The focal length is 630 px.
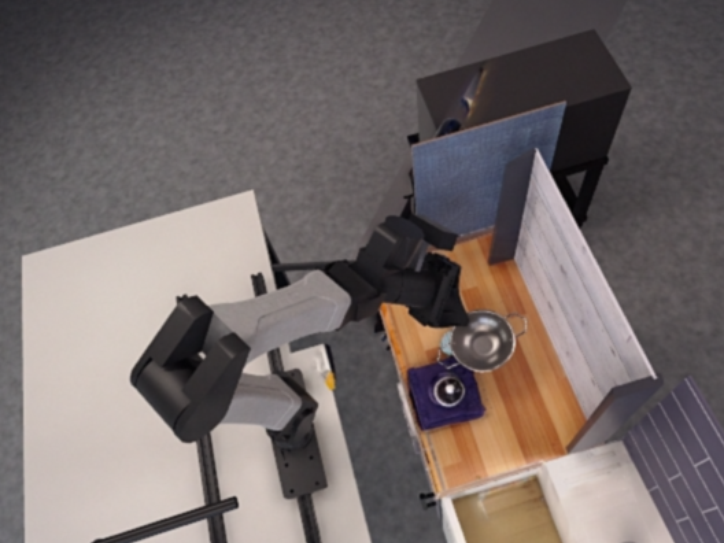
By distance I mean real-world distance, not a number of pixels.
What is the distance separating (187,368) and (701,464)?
1.935ft

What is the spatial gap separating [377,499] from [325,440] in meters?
0.519

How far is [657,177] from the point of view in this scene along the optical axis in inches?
69.56

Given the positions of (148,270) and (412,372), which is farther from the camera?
(148,270)

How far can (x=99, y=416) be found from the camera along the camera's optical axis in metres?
1.080

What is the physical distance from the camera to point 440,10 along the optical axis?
2.172m

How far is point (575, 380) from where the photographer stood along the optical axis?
97.0 cm

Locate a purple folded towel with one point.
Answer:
(428, 412)

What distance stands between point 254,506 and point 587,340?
0.559 meters

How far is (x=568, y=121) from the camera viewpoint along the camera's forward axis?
1308 millimetres

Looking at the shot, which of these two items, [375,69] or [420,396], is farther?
[375,69]

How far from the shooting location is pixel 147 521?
3.246ft

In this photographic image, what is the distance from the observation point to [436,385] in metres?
0.998

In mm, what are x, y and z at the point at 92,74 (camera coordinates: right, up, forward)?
(-936, 684, 2222)

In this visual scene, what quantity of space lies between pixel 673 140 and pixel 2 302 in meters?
1.985

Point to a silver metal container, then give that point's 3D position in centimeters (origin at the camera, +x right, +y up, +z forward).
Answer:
[483, 342], at (19.0, -11.1, 99.1)

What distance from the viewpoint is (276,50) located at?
217.4 centimetres

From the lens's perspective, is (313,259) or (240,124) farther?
(240,124)

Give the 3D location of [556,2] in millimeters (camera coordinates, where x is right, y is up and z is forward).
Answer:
(650, 903, 2126)
